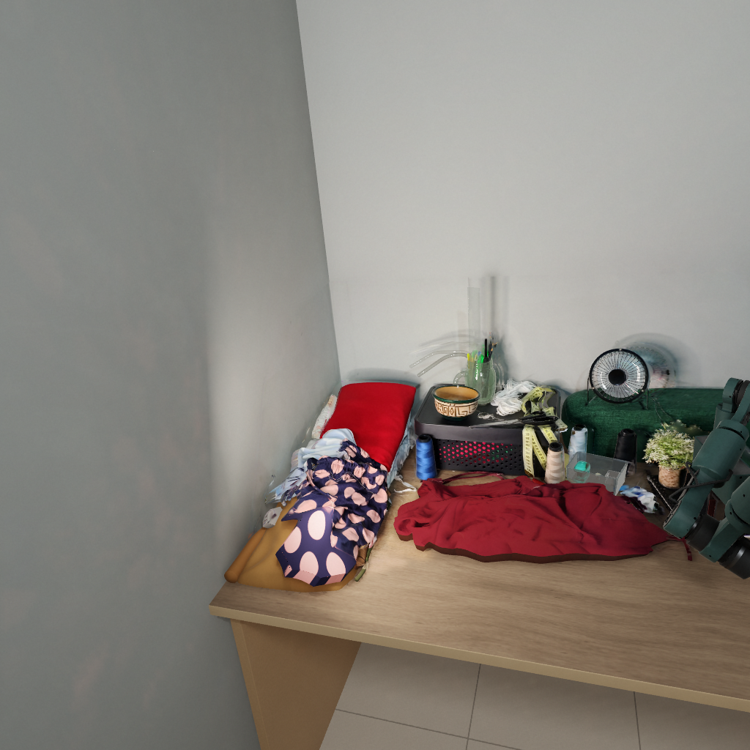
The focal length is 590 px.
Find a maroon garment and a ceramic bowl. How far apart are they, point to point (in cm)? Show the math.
Maroon garment: at (602, 530), depth ≈ 123.8 cm
Ceramic bowl: at (455, 402), depth ≈ 147.0 cm
Gap across the image ≈ 37.6 cm
Depth gap = 147.0 − 123.8 = 23.2 cm
Straight-line distance = √(gap across the image² + depth gap²) = √(37.6² + 23.2²) = 44.2 cm
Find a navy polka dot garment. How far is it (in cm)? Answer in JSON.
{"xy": [325, 536], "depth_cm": 118.2}
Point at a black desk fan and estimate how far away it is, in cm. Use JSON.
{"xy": [629, 377], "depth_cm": 146.9}
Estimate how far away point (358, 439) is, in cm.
150.5
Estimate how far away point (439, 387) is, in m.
1.565
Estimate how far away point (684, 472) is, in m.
1.356
